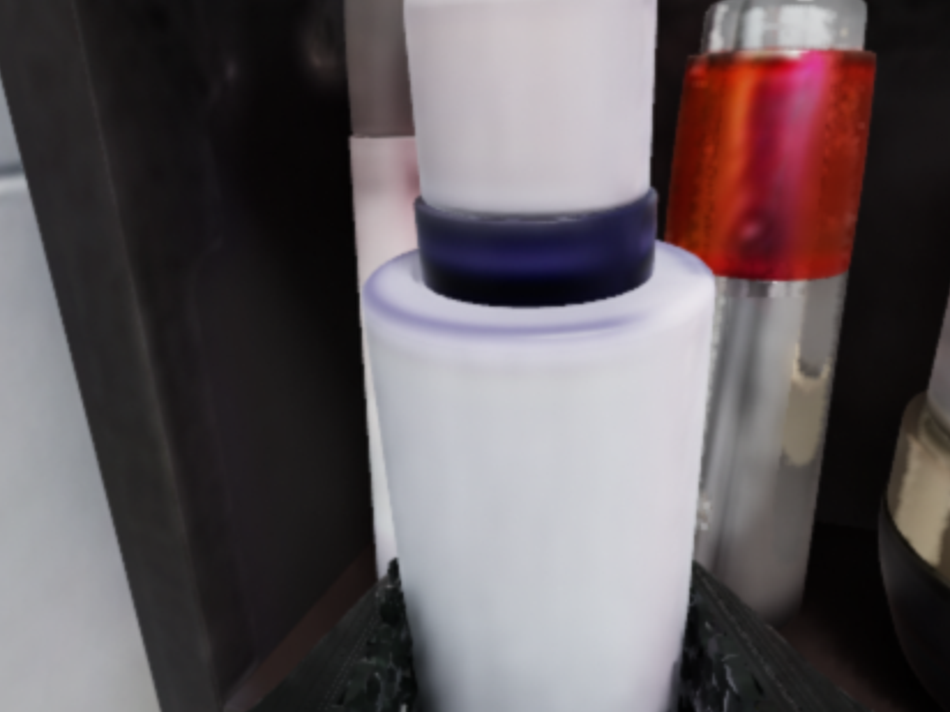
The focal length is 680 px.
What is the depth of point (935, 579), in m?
0.120
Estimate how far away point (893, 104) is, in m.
0.155
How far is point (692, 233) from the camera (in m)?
0.128
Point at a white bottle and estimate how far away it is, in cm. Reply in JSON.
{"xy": [607, 349], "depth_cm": 5.6}
